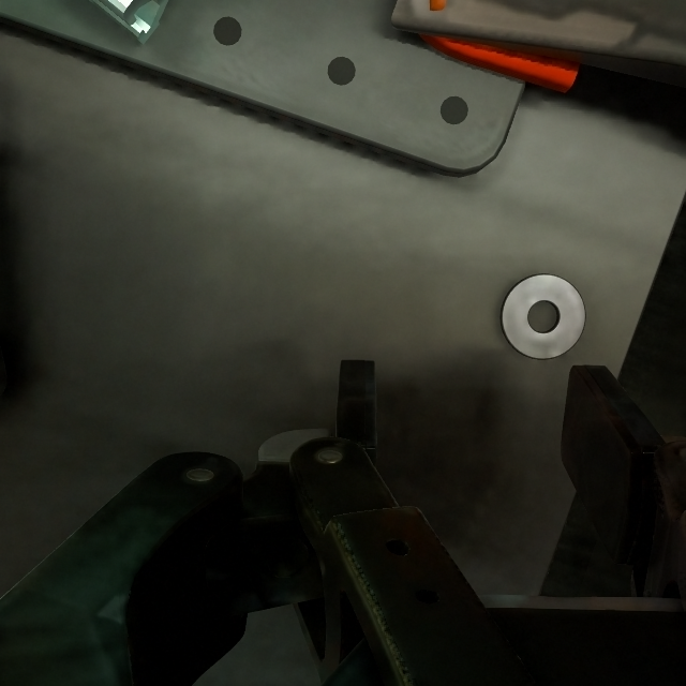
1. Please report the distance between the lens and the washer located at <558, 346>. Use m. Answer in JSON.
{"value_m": 0.188}
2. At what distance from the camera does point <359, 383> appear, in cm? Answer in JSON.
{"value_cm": 15.0}
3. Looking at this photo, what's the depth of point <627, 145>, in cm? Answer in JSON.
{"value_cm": 18.7}
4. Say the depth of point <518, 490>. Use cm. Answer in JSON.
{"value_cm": 19.3}
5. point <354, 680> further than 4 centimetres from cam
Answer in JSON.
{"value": true}
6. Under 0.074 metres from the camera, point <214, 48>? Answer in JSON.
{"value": false}
